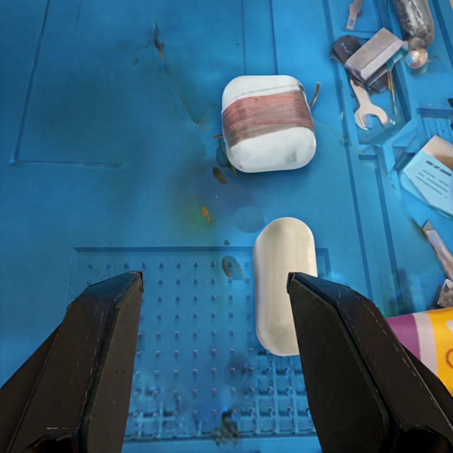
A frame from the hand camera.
| planar fingertip move to the earbud charging case @ (255,110) | right 25 mm and up 18 mm |
| the metal block @ (364,60) observed depth | 237 mm |
| the metal block @ (364,60) lateral side vs the fingertips | right |
| jaw alignment to the small silver wrench @ (358,88) | right 90 mm and up 21 mm |
| depth to the blade @ (355,9) | 264 mm |
| point (313,140) vs point (178,359) gripper proximity | point (178,359) |
| point (143,349) distance (gripper tips) | 88 mm |
